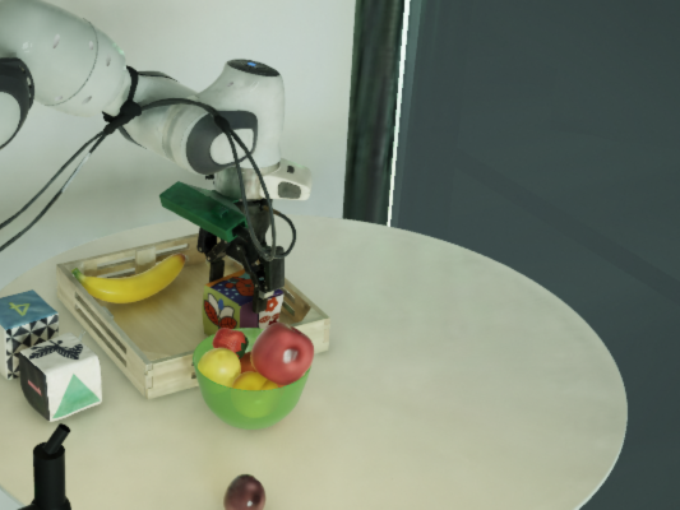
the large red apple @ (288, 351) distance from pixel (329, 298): 0.38m
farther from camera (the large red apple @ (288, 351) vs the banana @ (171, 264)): the banana
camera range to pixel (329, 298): 2.44m
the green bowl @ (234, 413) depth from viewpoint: 2.08m
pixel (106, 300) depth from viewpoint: 2.35m
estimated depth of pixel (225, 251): 2.26m
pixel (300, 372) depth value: 2.09m
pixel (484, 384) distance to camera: 2.26m
